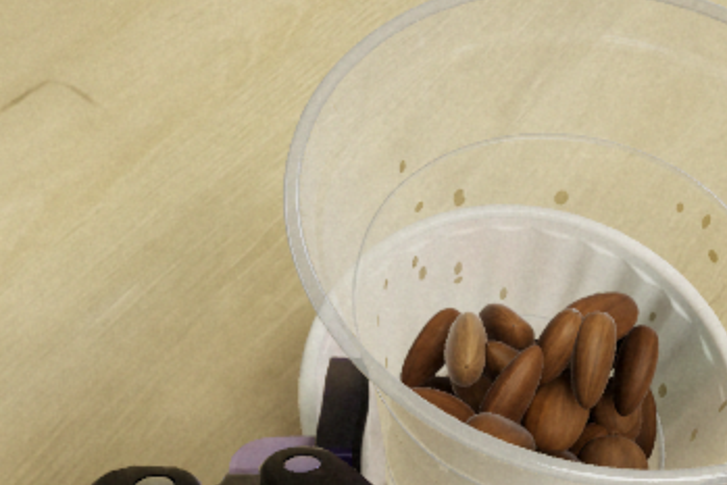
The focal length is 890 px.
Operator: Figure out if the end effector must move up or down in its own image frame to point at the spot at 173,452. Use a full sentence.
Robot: To be aimed dead at the spot at 173,452, I should move in my camera view down.
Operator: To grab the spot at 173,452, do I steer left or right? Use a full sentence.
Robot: Relative to my fingers, the spot at 173,452 is on my left.
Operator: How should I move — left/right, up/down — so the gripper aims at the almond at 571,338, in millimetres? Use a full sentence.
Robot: Depth aside, aligning with the almond at 571,338 needs a move of 7 mm to the right and 3 mm up.
